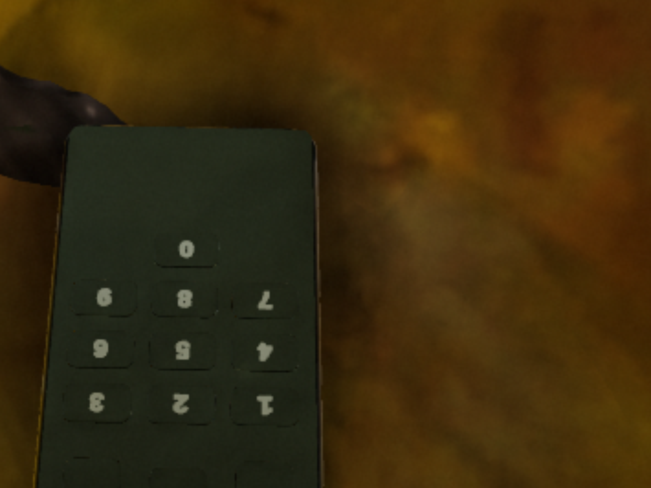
point (468, 483) range from camera = 20.7 centimeters.
measured distance point (327, 287) to point (193, 235) = 3.9 centimeters.
point (523, 272) distance from lens = 20.6 centimeters.
depth at point (574, 120) = 19.6 centimeters.
